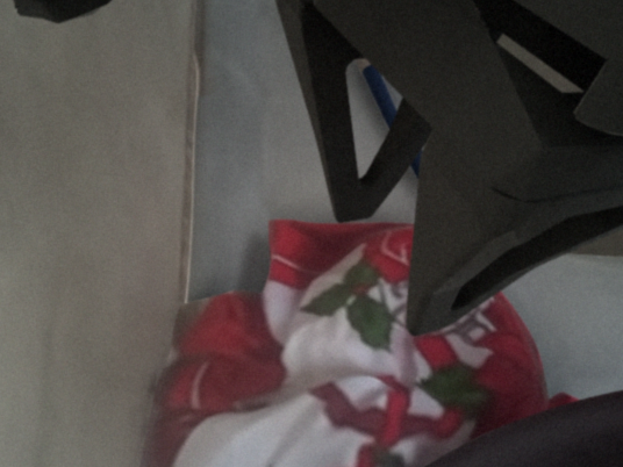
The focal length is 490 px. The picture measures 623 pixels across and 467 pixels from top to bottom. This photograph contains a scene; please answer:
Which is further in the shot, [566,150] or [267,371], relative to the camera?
[267,371]

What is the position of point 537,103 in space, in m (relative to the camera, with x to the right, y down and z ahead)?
(0.032, -0.018, 0.068)

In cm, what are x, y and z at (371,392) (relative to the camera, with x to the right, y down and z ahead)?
(1.9, 4.9, 15.1)

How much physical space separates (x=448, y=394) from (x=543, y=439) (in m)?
0.035

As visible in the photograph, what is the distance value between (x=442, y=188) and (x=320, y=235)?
15.3 centimetres

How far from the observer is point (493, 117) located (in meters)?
0.071

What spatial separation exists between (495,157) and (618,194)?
2.7 cm

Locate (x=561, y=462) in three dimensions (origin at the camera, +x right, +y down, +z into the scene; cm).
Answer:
(7.0, 6.4, 13.6)

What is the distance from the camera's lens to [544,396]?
0.196 metres

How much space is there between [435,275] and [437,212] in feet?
0.064

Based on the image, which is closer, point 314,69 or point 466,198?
point 466,198

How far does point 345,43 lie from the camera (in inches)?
4.91

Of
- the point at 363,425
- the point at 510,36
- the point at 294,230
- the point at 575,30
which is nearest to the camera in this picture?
the point at 575,30

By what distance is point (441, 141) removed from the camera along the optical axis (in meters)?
0.079

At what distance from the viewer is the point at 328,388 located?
0.154 metres

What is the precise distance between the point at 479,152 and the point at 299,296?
0.458 feet

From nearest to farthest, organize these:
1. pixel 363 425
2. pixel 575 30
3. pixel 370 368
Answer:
pixel 575 30, pixel 363 425, pixel 370 368

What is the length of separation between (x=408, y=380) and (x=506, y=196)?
0.111 meters

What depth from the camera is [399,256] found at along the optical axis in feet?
0.669

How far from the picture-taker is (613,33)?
0.176 ft

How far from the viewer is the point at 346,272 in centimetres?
21.0

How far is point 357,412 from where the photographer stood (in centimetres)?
14.8
